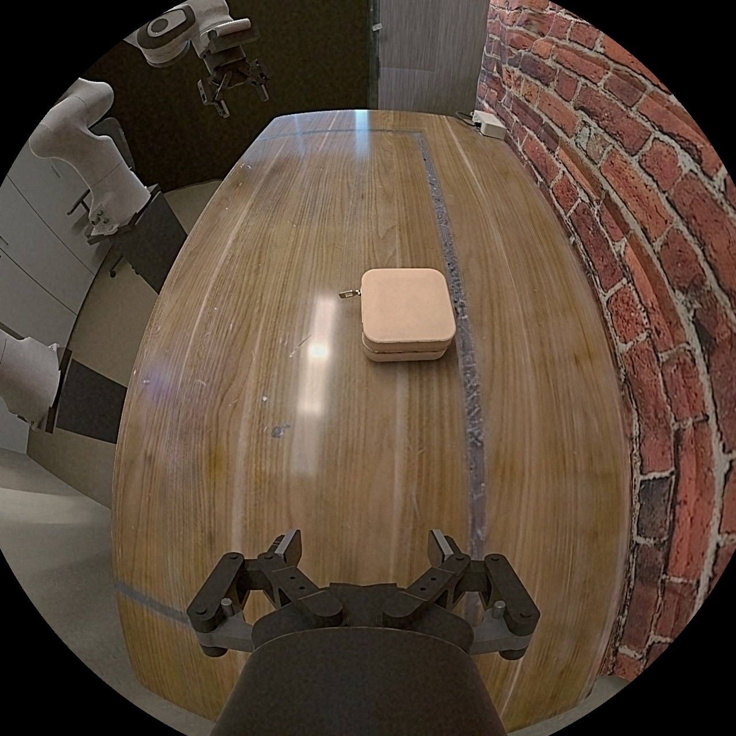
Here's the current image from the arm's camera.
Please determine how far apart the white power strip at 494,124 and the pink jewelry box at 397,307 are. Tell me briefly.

Somewhere around 767 mm.

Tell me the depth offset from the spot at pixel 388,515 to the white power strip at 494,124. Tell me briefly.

by 281 mm

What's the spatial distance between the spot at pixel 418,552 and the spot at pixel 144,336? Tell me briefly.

Estimated: 478 mm.

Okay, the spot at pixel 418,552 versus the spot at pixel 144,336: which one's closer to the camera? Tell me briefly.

Going with the spot at pixel 418,552.

